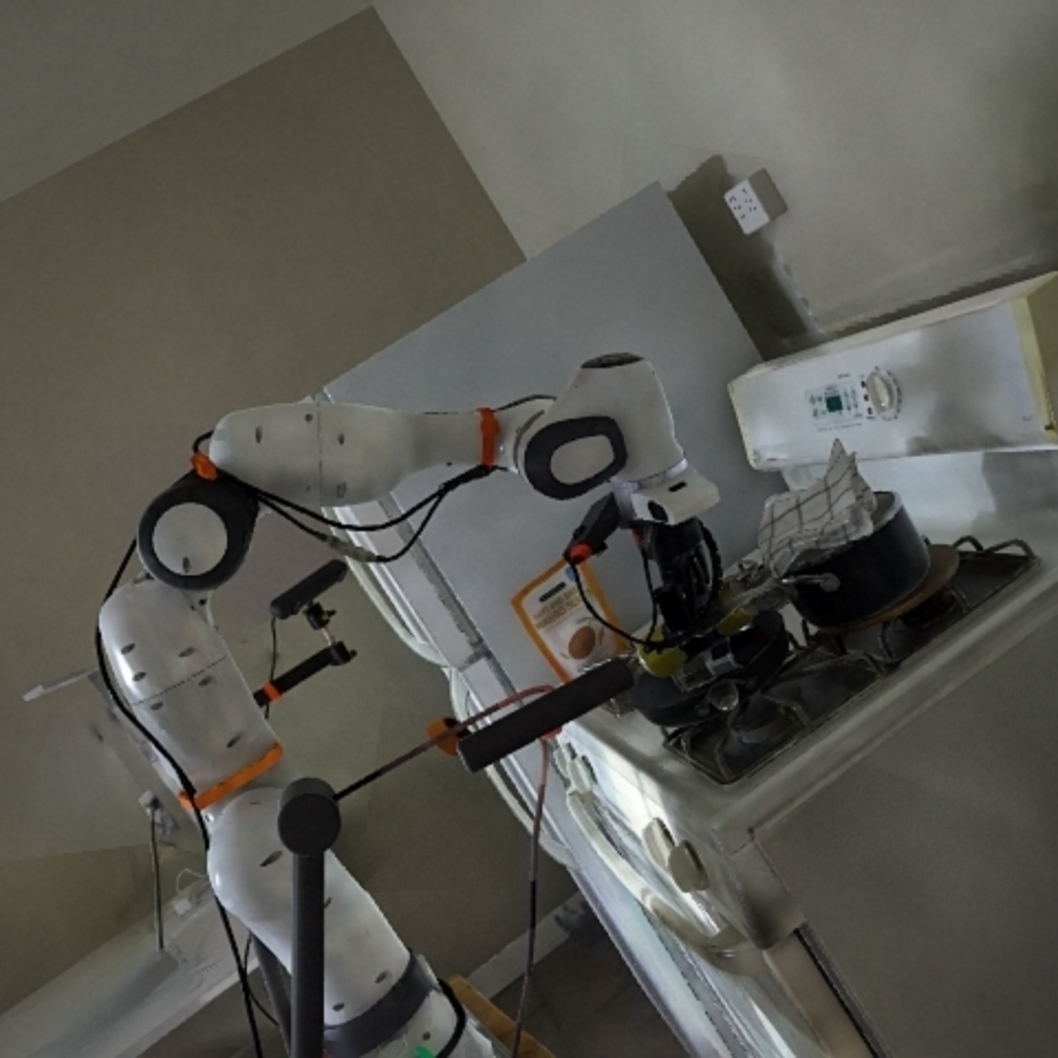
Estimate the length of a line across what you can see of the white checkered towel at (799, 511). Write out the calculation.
Actual span ≈ 13.7 cm
Edge pixels: (758, 532), (865, 480)
Span in the image = √((865 - 758)² + (532 - 480)²) = 119 px
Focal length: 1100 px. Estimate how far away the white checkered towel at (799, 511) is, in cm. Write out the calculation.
Distance from the camera = focal length · actual span / span in the image = 1100 · 13.7 / 119 = 126.6 cm
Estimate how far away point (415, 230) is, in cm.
297.1
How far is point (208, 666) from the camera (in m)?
1.094
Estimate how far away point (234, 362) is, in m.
2.852
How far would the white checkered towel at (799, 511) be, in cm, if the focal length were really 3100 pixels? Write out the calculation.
Distance from the camera = focal length · actual span / span in the image = 3100 · 13.7 / 119 = 356.9 cm
